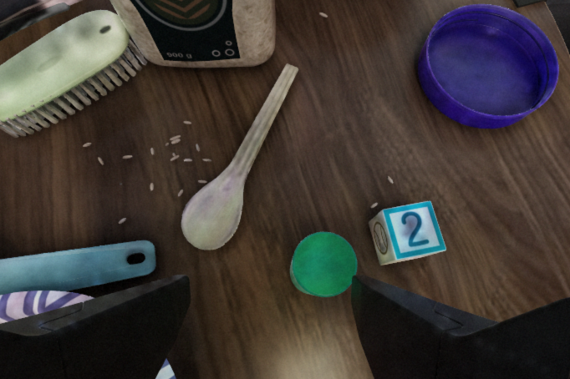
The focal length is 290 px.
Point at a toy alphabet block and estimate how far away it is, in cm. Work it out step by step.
Pixel: (409, 229)
Endpoints: (373, 240), (437, 224)
Span in the image = sqrt((437 - 373)^2 + (240 - 224)^2) = 66 px
Actual span ≈ 3.9 cm
Distance from the camera = focal length * actual span / span in the image = 290 * 3.9 / 66 = 17.1 cm
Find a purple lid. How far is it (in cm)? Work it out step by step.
Pixel: (457, 76)
Endpoints: (427, 37), (548, 98)
Span in the image = sqrt((548 - 427)^2 + (98 - 37)^2) = 136 px
Actual span ≈ 9.6 cm
Distance from the camera = focal length * actual span / span in the image = 290 * 9.6 / 136 = 20.5 cm
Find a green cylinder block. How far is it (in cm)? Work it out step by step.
Pixel: (330, 267)
Endpoints: (291, 264), (356, 264)
Span in the image = 356 - 291 = 65 px
Actual span ≈ 2.9 cm
Distance from the camera = focal length * actual span / span in the image = 290 * 2.9 / 65 = 12.9 cm
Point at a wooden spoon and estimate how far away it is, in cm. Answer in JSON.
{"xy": [223, 214], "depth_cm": 19.5}
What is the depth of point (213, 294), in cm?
18.5
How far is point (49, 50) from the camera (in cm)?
19.2
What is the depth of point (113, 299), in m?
0.070
